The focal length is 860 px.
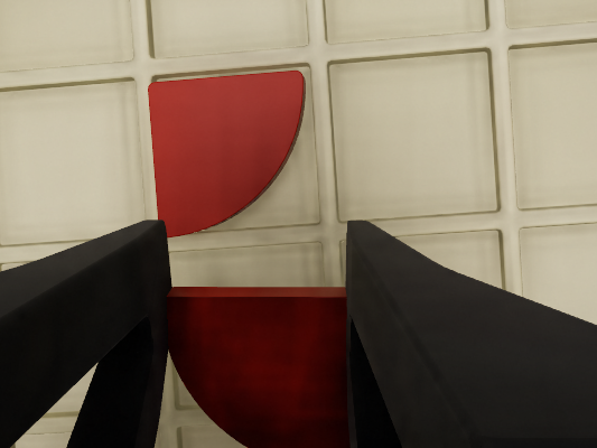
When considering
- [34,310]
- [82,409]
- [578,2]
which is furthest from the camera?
[578,2]

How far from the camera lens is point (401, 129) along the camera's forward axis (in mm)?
142

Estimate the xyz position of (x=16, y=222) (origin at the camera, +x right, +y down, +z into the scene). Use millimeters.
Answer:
(-49, 0, 149)

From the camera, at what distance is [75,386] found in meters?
0.15

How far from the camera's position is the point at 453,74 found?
0.463 ft

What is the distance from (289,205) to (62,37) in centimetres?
4.8

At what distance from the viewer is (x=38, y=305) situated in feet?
0.22

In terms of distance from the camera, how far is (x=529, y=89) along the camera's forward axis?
0.460 feet

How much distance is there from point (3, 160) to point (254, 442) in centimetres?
6.8

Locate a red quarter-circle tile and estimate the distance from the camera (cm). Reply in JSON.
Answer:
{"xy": [227, 162], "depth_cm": 14.0}

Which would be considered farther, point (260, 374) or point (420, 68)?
point (420, 68)

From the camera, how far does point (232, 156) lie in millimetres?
140

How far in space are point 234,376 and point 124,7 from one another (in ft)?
0.22

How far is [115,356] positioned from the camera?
0.10 meters

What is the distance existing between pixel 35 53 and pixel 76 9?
0.034ft

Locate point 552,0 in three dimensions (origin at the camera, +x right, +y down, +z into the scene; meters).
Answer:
(0.042, -0.037, 0.139)

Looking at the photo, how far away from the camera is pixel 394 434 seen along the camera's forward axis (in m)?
0.10

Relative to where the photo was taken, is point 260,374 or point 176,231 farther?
point 176,231
